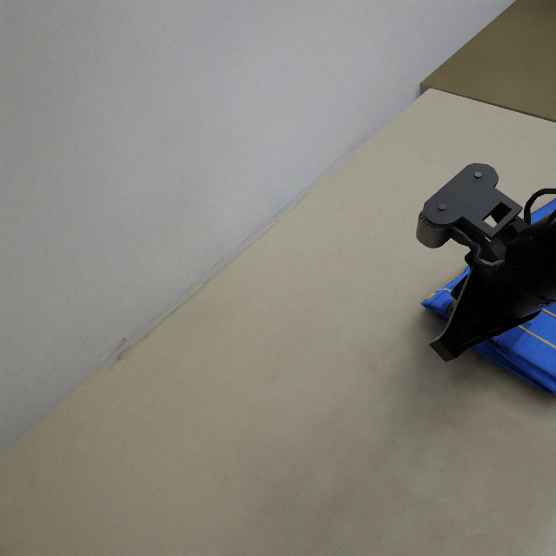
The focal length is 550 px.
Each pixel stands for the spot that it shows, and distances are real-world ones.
what is distance between pixel (x=20, y=305) and pixel (x=49, y=432)
Looks like 15.1 centimeters.
Estimate the camera's range to pixel (x=392, y=395).
Pixel (x=392, y=395) sits about 53.9 centimeters away.
Tell me the distance between the camera and pixel (x=302, y=360).
Around 58.8 centimeters.
Straight-line distance, pixel (x=143, y=439) to pixel (x=263, y=146)?
~37.4 centimeters
How far is pixel (x=20, y=305) from where the picture was taken?
It's 54.9 centimeters away.
For this image, determine the depth of pixel (x=49, y=432).
Somewhere near 60.1 centimeters.
